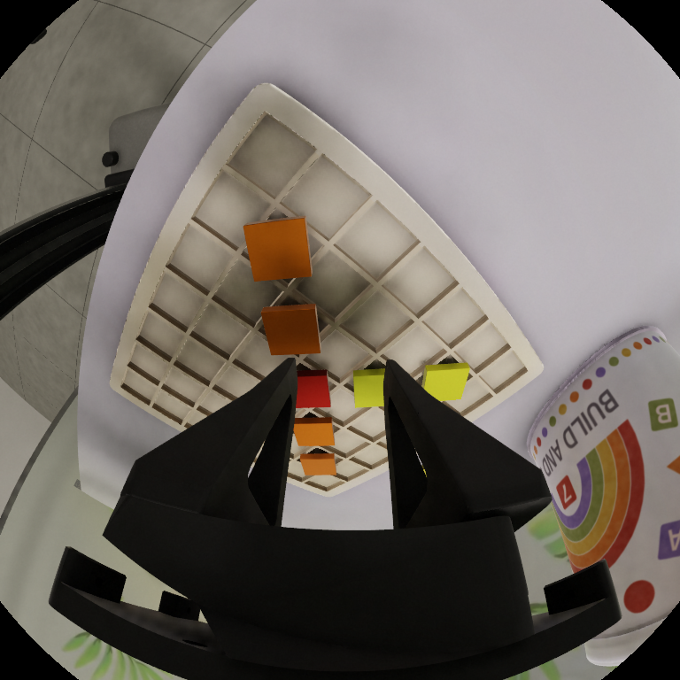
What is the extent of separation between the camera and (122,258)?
12.7 cm

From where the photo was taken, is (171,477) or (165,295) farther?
(165,295)

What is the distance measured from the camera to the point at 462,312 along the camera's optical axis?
145 millimetres

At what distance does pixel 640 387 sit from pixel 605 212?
0.117 m

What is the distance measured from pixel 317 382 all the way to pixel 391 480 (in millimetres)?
76

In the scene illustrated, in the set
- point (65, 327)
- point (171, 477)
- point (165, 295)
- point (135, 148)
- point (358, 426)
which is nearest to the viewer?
point (171, 477)

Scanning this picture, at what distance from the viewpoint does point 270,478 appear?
0.090 meters

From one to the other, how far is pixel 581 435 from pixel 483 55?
0.230 m

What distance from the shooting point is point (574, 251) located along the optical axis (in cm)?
12.2

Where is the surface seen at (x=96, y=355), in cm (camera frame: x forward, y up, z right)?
(16.7, -1.1, -18.0)

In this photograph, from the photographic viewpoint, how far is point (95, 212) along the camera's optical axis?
1.188 ft

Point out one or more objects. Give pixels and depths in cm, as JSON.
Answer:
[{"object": "orange square tile", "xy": [284, 339], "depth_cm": 14.3}, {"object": "yellow square tile", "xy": [444, 378], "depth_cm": 15.8}]

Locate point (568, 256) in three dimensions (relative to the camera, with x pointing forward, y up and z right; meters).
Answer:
(0.124, 0.046, 0.126)

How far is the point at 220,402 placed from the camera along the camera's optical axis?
186 mm

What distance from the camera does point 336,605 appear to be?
0.029 metres

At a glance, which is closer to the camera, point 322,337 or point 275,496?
point 275,496

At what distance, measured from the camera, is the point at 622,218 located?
0.348 ft

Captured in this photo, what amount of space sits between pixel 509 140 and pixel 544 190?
3.1 cm
